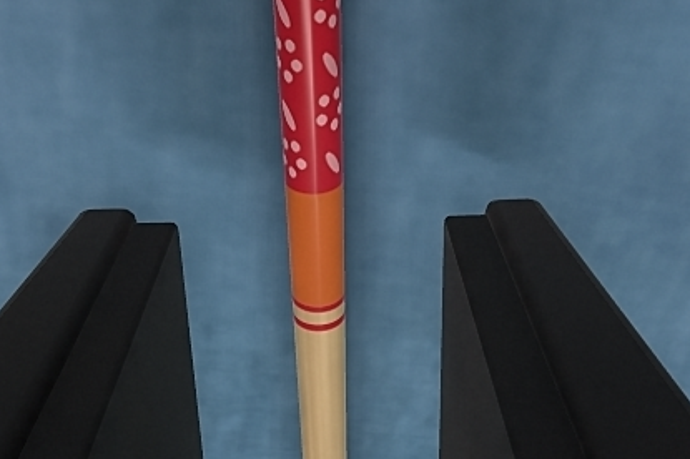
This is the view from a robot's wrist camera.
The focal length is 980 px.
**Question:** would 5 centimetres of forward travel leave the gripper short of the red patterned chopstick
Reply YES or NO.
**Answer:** NO

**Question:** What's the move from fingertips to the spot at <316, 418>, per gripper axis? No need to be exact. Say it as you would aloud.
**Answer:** left: zero centimetres, down: three centimetres and forward: three centimetres

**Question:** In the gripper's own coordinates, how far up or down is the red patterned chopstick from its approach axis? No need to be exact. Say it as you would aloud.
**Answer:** up: one centimetre

